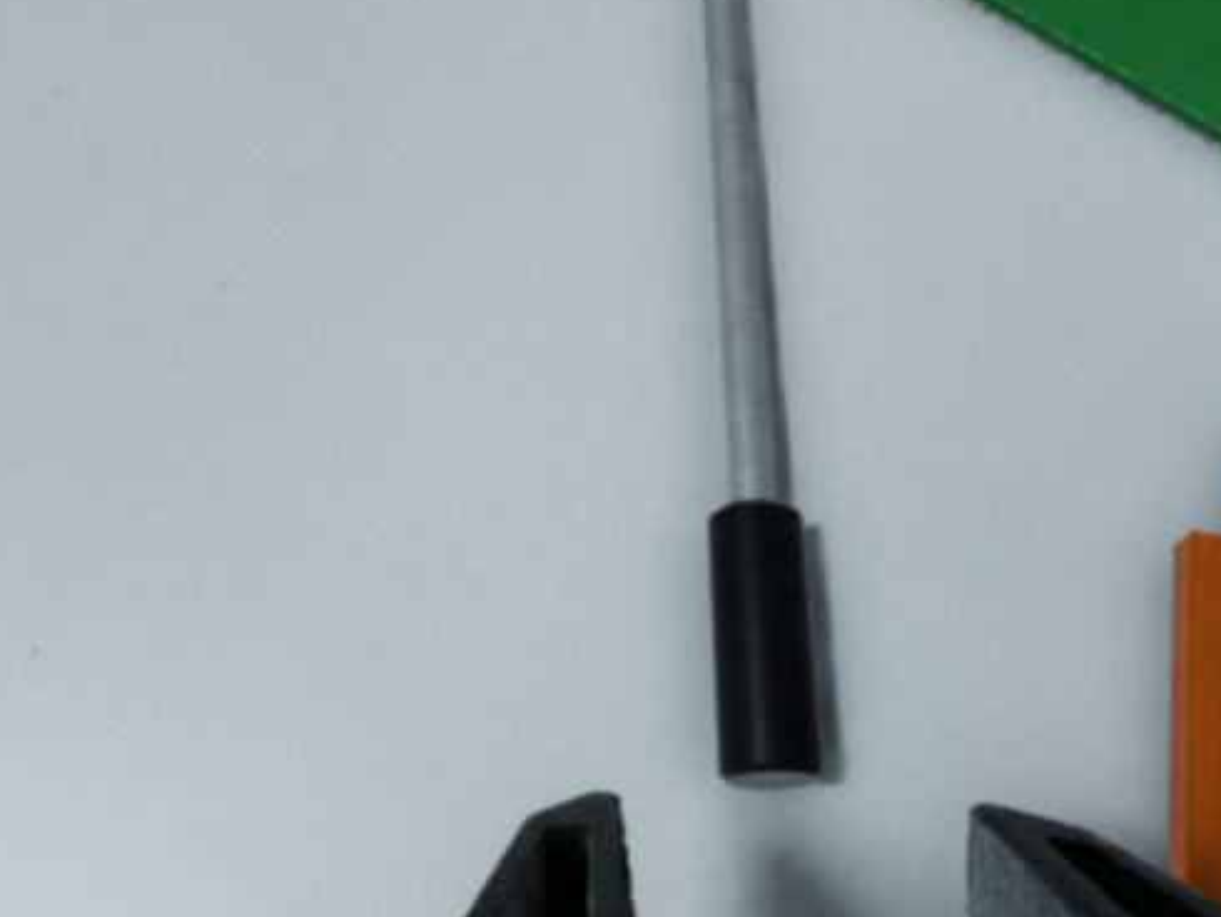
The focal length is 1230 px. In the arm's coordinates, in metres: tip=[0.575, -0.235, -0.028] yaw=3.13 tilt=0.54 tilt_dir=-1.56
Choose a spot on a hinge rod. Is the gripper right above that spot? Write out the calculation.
Hinge rod: at (778, 639)
Spot straight below the gripper: (749, 892)
Offset right in the image ≈ 0.004 m
Offset up in the image ≈ 0.026 m
Image right, in the arm's axes = (cos(yaw), sin(yaw)) = (cos(3.13), sin(3.13)) = (-1.000, 0.012)
Image up, in the arm's axes = (-sin(yaw), cos(yaw)) = (-0.012, -1.000)
Move = offset right × image right + offset up × image up = 0.004 × (-1.000, 0.012) + 0.026 × (-0.012, -1.000) = (-0.004, -0.026) m
New position = tip + move = (0.575, -0.235) + (-0.004, -0.026) = (0.571, -0.261) m
Length of the move = √((-0.004)² + (-0.026)²) = 0.026 m
Lined up (within 0.02 m)? 0.026 ≥ 0.02, so no
